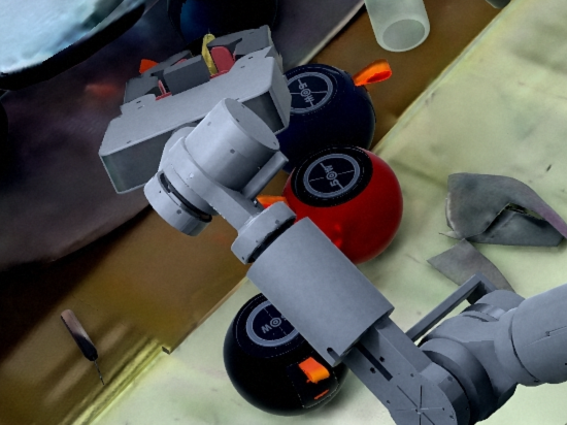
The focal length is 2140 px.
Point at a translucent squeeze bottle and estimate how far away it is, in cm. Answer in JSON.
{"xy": [400, 24], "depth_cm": 248.3}
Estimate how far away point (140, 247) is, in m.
2.413
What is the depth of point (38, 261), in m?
2.425
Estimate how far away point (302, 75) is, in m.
2.394
